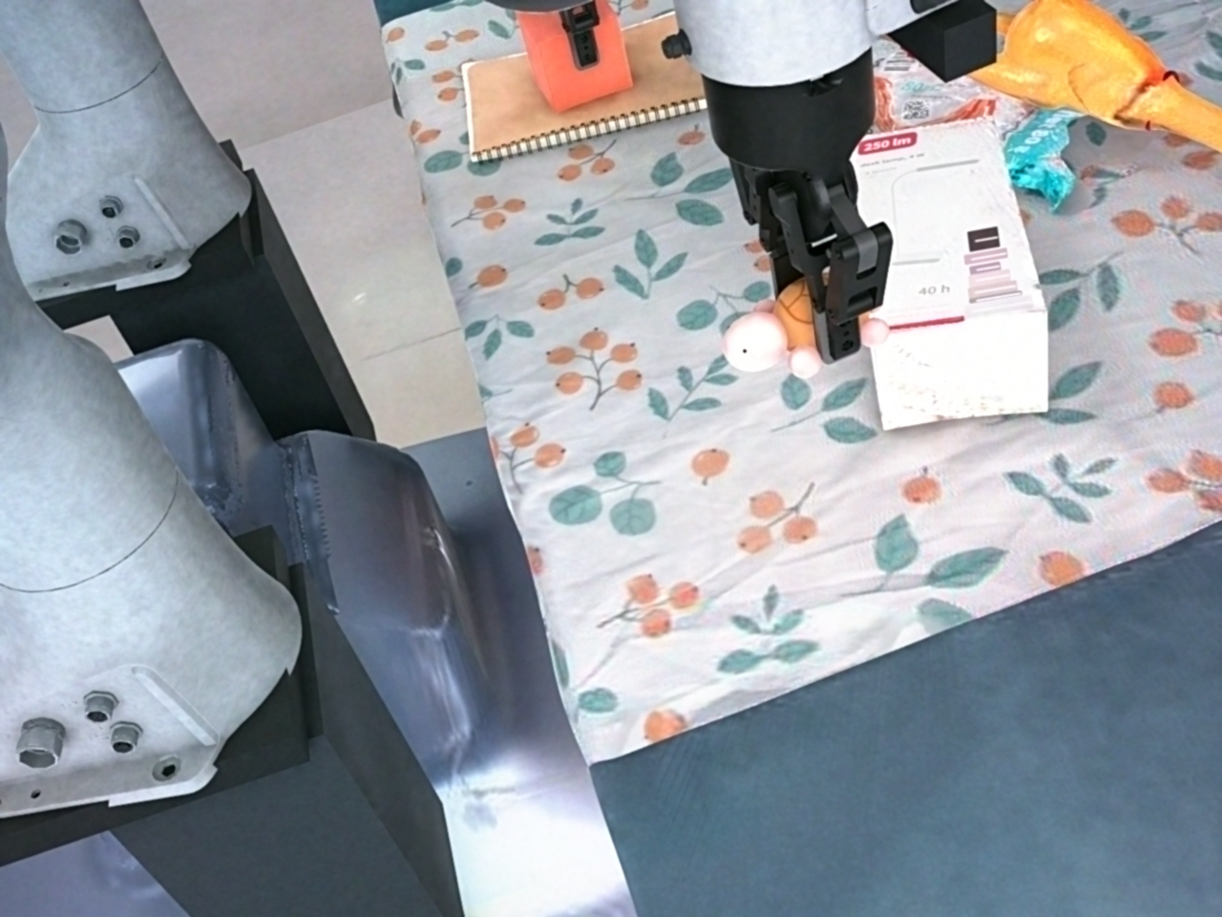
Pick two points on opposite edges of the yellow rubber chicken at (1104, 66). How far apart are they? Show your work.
Physical span ≈ 6.7 cm
Edges: (1093, 115), (1116, 19)
Apparent span = √((1116 - 1093)² + (115 - 19)²) = 99 px
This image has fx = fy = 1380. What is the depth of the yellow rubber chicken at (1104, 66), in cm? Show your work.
Distance = focal length × physical span / apparent span = 1380 × 6.7 / 99 = 93.4 cm
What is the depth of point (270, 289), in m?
1.177
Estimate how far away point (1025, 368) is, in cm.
82.4
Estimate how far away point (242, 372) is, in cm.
122.7
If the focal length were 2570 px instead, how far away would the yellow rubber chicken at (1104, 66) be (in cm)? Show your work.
Distance = focal length × physical span / apparent span = 2570 × 6.7 / 99 = 173.9 cm
